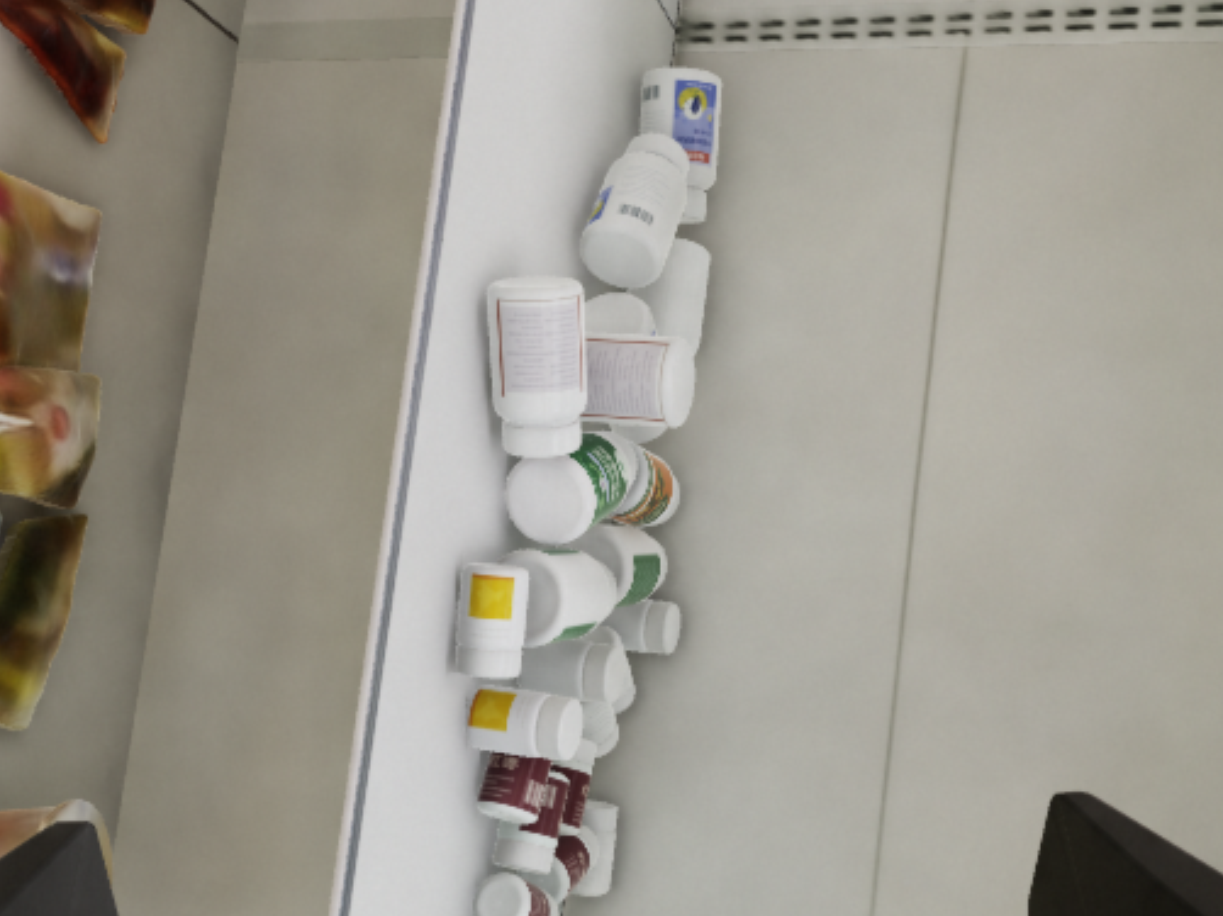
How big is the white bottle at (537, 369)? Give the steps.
Physical size ~ 7.5 cm
Endpoints: (534, 277), (540, 428)
Apparent size = sqrt((540 - 534)**2 + (428 - 277)**2) = 151 px
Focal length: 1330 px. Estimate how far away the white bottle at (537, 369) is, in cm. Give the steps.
Depth = focal length * physical size / apparent size = 1330 * 7.5 / 151 = 66.1 cm
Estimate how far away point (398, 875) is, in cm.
62.4
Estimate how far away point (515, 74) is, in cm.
66.0
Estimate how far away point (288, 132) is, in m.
0.970
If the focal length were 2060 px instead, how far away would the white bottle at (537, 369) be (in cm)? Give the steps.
Depth = focal length * physical size / apparent size = 2060 * 7.5 / 151 = 102.3 cm
